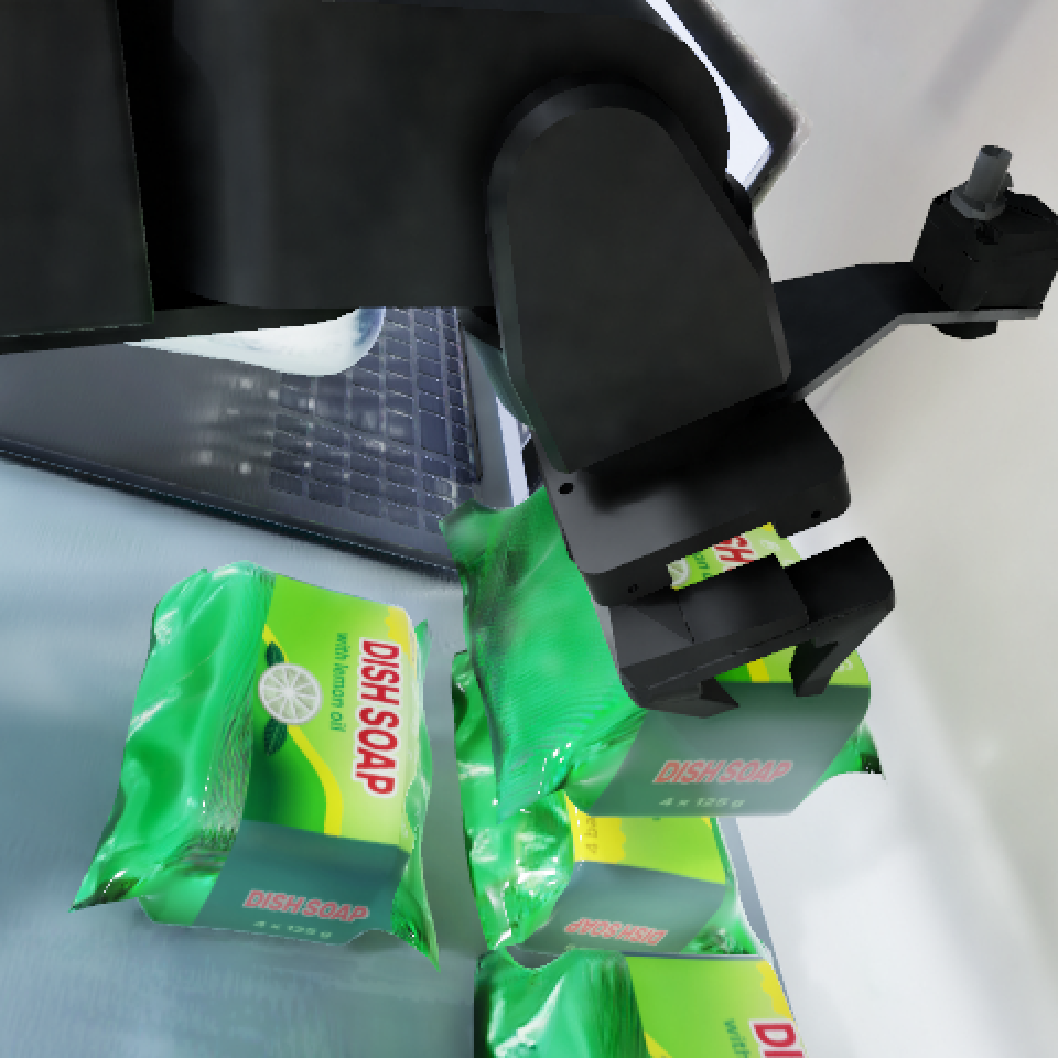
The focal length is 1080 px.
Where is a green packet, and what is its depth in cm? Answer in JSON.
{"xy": [221, 810], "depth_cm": 30.8}
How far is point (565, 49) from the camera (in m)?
0.189
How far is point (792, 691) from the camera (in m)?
0.296
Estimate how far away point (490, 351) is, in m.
0.241
